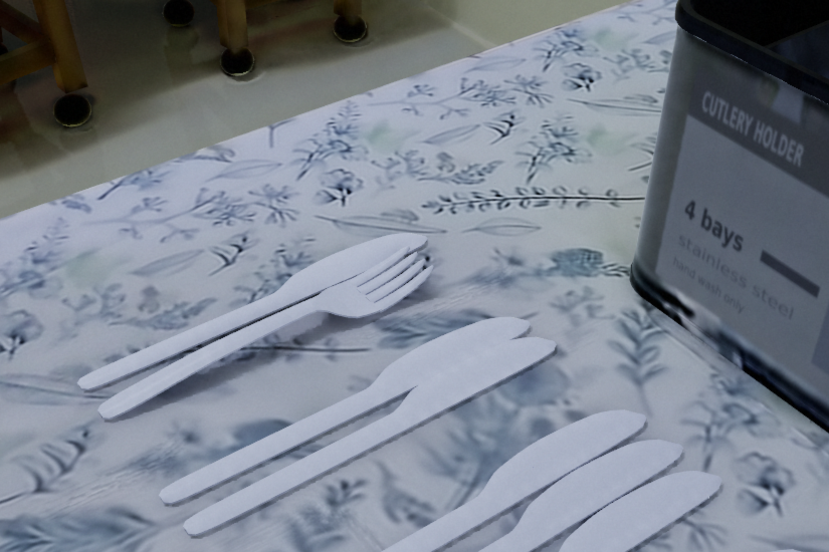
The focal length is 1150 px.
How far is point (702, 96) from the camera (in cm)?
43.4
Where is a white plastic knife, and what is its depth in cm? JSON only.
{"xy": [431, 365], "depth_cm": 47.3}
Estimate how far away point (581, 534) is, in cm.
40.9
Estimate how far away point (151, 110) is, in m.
2.100
